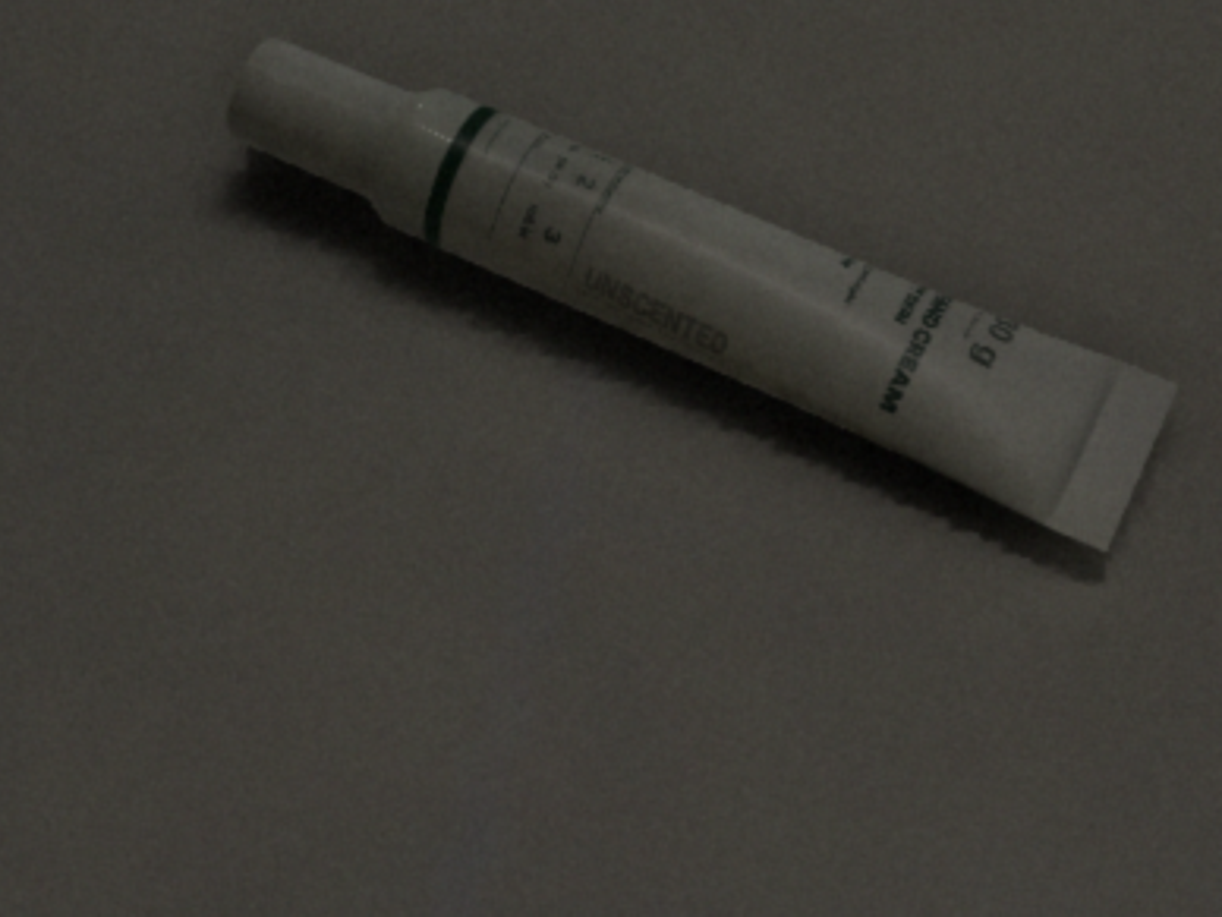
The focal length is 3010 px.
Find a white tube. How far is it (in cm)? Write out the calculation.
Position in the image: (877, 345)
Opposite edges: (438, 175), (1142, 468)
Size in the image = √((1142 - 438)² + (468 - 175)²) = 763 px
True size ≈ 10.9 cm
Depth = focal length × true size / size in the image = 3010 × 10.9 / 763 = 43.0 cm
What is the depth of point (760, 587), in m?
0.41
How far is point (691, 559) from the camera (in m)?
0.42
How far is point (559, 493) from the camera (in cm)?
42.4
